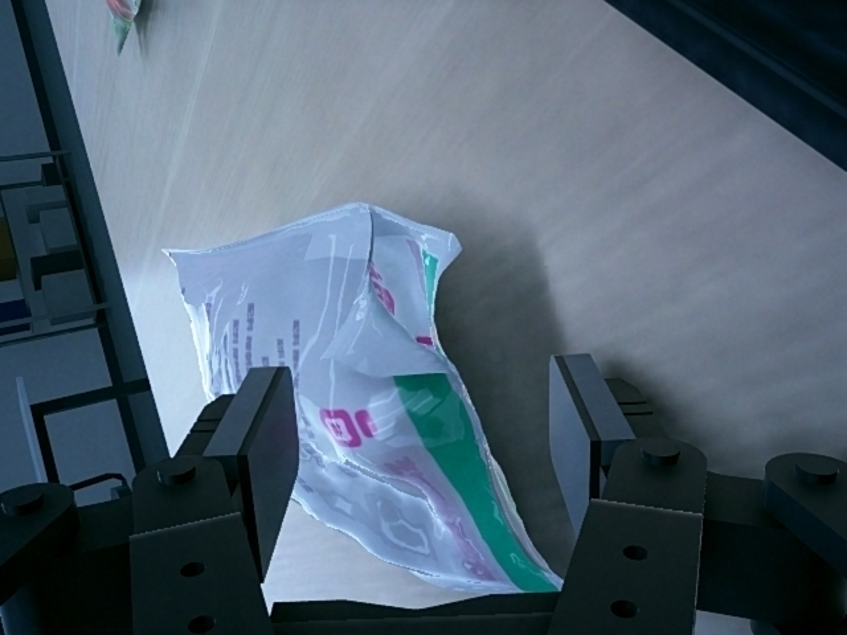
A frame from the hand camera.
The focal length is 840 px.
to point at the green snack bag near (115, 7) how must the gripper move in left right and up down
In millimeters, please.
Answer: Left by 146mm / up by 77mm
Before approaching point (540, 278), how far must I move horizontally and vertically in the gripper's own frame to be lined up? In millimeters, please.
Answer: Right by 24mm / up by 20mm
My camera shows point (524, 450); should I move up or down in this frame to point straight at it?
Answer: Down
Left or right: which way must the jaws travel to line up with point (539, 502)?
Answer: Right
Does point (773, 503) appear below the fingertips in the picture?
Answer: Yes
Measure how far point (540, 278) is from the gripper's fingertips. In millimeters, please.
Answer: Roughly 38mm
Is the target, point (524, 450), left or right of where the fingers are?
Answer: Right
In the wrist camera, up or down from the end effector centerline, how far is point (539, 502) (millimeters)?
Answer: Down by 32mm
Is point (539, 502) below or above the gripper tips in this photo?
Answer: Below
